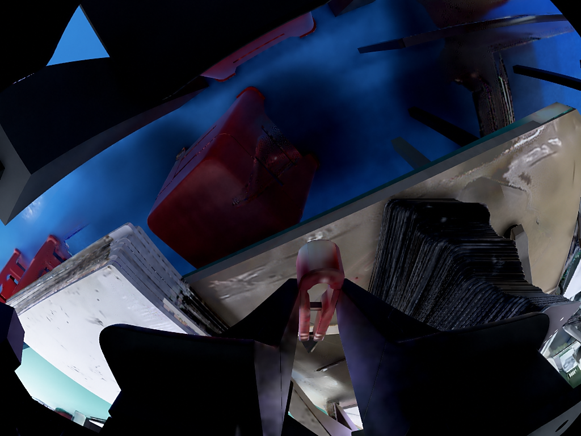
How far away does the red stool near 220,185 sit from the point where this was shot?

about 20.8 in

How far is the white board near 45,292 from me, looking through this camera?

about 9.2 in

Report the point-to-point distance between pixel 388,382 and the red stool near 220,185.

about 20.2 in

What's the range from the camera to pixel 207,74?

about 23.3 in

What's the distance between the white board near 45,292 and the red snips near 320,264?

about 14.2 in

